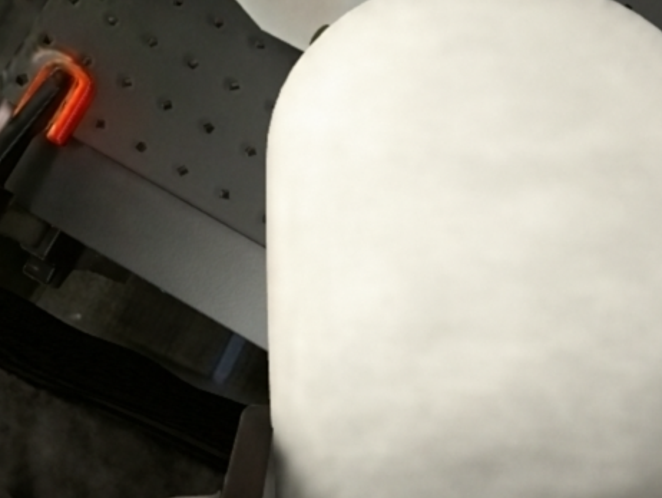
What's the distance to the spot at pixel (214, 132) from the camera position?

roughly 433 millimeters

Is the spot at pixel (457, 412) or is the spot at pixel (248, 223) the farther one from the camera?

the spot at pixel (248, 223)

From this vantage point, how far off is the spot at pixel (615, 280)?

roughly 137 millimeters

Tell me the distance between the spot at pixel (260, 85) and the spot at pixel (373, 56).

roughly 289 millimeters

